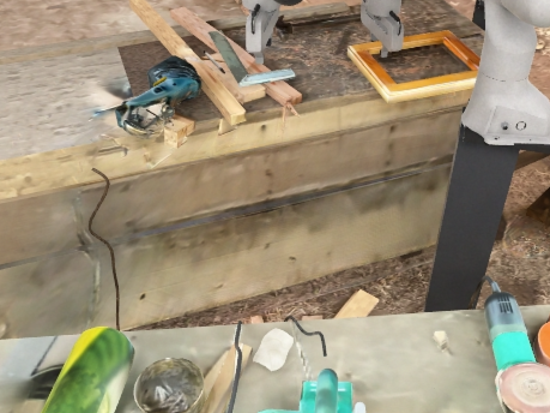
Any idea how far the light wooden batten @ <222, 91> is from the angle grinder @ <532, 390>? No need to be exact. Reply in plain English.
distance from the light wooden batten @ <222, 91> to the angle grinder @ <532, 390> is roughly 3 feet
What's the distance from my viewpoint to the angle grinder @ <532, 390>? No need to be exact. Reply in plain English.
The angle grinder @ <532, 390> lies at roughly 3 feet from the camera.
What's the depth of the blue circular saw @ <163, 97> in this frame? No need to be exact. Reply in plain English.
The picture puts the blue circular saw @ <163, 97> at a depth of 5 feet.
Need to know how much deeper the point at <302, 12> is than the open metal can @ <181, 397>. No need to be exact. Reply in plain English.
The camera's distance to the point at <302, 12> is greater than its distance to the open metal can @ <181, 397> by 3 feet.
